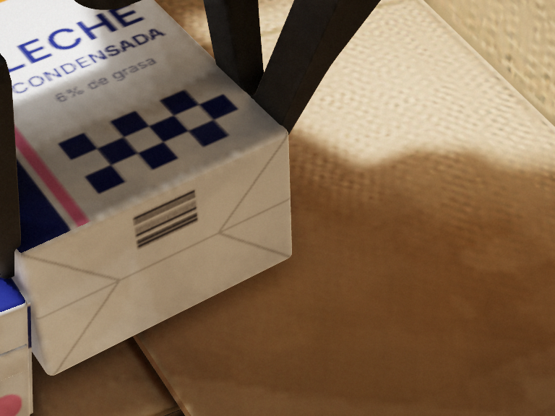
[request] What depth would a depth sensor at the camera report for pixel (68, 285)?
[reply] 25.6 cm.
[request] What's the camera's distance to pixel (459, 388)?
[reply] 29.8 cm.
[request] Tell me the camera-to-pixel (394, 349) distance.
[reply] 30.4 cm.
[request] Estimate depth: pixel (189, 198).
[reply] 26.1 cm.
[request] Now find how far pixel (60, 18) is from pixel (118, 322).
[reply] 7.3 cm.
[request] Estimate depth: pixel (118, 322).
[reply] 27.2 cm.
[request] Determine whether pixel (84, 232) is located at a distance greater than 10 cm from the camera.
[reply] Yes.
